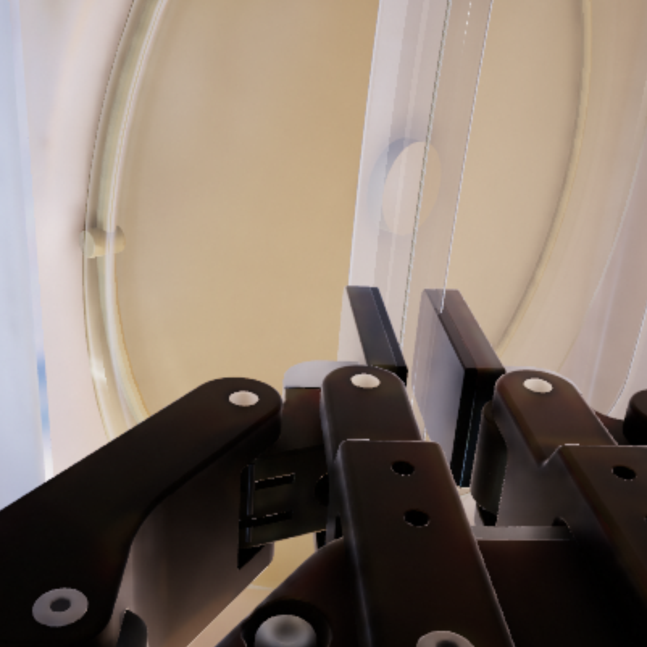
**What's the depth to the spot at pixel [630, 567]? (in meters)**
The camera is 0.084 meters from the spot at pixel [630, 567].

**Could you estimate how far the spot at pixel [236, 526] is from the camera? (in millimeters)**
Around 113 millimeters.

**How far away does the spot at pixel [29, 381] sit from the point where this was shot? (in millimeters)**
Somewhere near 191 millimeters.

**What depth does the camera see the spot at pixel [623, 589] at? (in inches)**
Approximately 3.3 inches.

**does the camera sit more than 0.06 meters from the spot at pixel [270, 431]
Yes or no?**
yes

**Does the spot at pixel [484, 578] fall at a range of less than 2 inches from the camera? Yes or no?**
no

